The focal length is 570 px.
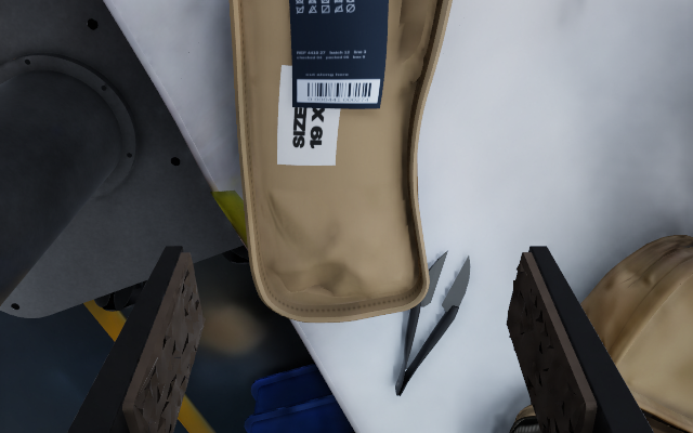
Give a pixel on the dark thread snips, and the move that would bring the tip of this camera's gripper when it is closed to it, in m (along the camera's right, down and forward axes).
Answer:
(454, 293), offset (0.058, 0.025, 0.178)

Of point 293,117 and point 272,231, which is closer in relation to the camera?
point 293,117

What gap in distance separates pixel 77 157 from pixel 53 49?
0.550ft

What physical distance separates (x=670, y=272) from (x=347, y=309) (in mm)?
150

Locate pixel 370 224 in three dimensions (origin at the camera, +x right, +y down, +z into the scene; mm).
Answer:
(10, 4, 246)

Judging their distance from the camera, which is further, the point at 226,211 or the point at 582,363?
the point at 226,211

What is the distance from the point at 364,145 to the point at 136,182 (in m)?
0.605

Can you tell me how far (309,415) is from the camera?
119.2 cm

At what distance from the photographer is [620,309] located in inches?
11.05

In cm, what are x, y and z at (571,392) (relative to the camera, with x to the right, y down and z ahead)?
(4.2, 3.3, 10.6)

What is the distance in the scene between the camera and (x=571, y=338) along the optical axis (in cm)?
11.3

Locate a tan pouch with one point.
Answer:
(309, 196)

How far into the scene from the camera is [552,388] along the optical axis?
4.54 inches

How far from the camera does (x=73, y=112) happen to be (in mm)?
627

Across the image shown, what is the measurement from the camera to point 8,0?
2.129ft

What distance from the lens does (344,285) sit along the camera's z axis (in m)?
0.263

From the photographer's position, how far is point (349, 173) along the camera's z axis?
0.235 metres

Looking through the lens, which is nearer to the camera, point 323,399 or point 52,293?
point 52,293

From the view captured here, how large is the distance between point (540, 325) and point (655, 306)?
168 mm
